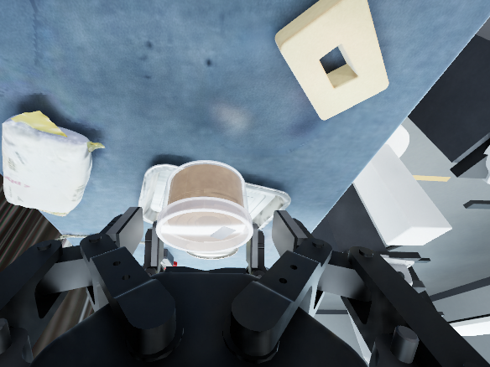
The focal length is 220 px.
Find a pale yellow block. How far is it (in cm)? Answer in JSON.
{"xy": [333, 92], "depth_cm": 22.5}
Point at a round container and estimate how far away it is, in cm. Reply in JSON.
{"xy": [209, 213], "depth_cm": 16.5}
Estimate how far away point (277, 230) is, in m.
0.138
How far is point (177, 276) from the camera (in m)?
0.081
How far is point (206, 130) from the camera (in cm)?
29.9
